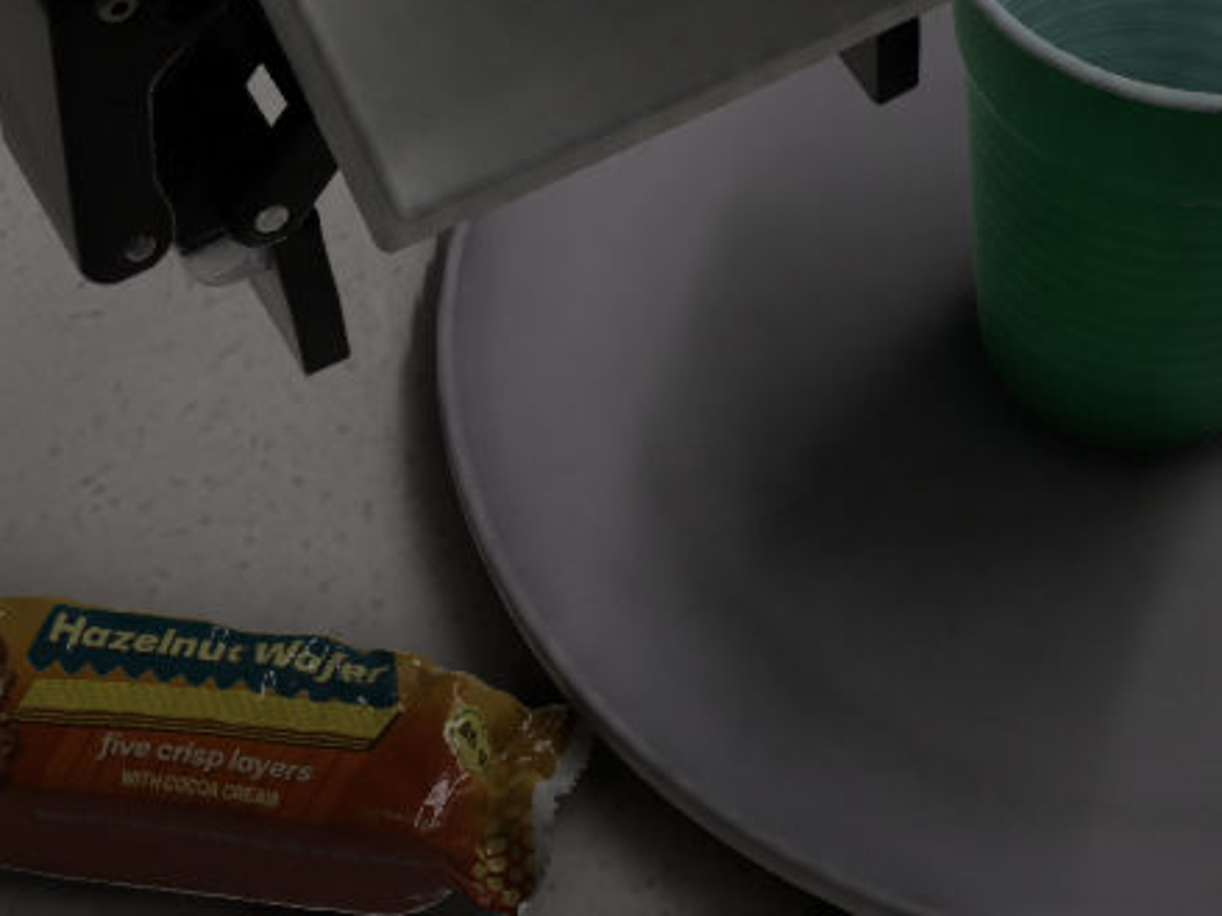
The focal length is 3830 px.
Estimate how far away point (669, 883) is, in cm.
66.1
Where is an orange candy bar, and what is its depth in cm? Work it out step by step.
Location: (118, 714)
Opposite edges: (190, 893), (242, 629)
Span in pixels = √((242 - 190)² + (893 - 629)²) = 269 px
Actual span ≈ 4.6 cm
Depth = focal length × actual span / span in pixels = 3830 × 4.6 / 269 = 65.5 cm
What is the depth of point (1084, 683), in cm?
67.9
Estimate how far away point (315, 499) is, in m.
0.71
